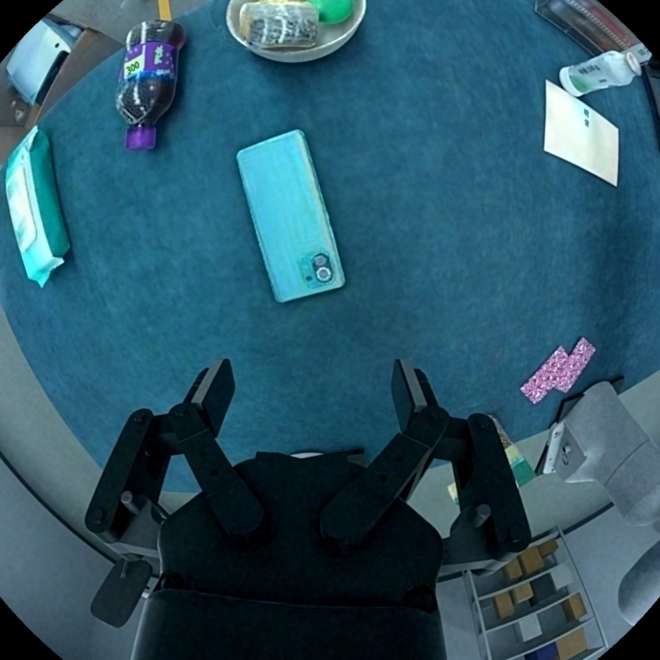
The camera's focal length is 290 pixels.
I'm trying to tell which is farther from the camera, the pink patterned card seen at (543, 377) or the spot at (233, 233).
pink patterned card seen at (543, 377)
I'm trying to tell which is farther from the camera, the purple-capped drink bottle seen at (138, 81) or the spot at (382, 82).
spot at (382, 82)
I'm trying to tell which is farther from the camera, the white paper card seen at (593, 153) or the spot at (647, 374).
spot at (647, 374)
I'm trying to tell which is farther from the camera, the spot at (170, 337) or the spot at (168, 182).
spot at (170, 337)
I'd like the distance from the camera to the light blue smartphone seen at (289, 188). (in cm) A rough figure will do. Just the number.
24
